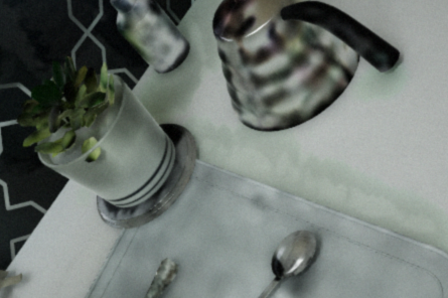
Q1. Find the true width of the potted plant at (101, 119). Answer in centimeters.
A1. Maybe 11.3cm.

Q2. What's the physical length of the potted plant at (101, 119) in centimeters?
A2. I'd say 17.0cm.

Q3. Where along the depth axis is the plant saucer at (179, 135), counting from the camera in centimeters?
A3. Depth: 76.1cm.

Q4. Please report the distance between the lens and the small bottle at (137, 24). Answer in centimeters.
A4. Depth: 80.3cm.

